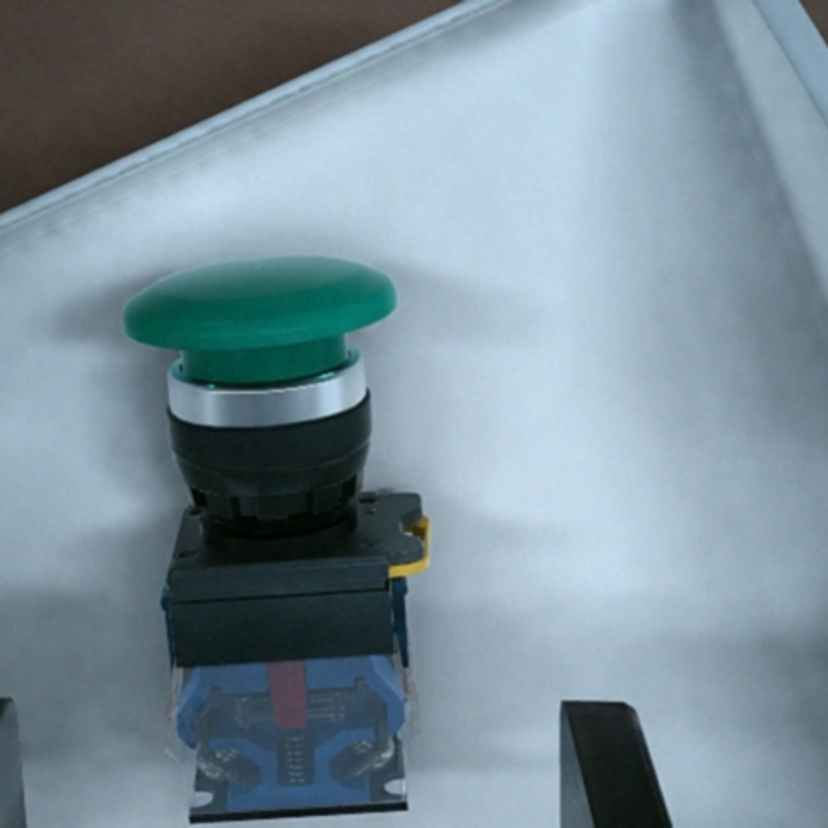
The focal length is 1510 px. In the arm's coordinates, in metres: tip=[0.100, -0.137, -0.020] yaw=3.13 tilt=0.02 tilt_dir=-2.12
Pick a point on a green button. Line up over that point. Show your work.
Green button: pixel (299, 627)
Spot straight below the gripper: (319, 609)
Error right in the picture ≈ -0.003 m
Error up in the picture ≈ -0.003 m
Picture right, in the arm's axes = (cos(yaw), sin(yaw)) = (cos(3.13), sin(3.13)) = (-1.000, 0.012)
Picture up, in the arm's axes = (-sin(yaw), cos(yaw)) = (-0.012, -1.000)
Move = error right · picture right + error up · picture up = -0.003 · (-1.000, 0.012) + (-0.003) · (-0.012, -1.000) = (0.003, 0.003) m
New position = tip + move = (0.100, -0.137) + (0.003, 0.003) = (0.103, -0.134) m
Distance to move = √(0.003² + 0.003²) = 0.004 m
Lined up before moving (within 0.02 m)? 0.004 < 0.02, so yes
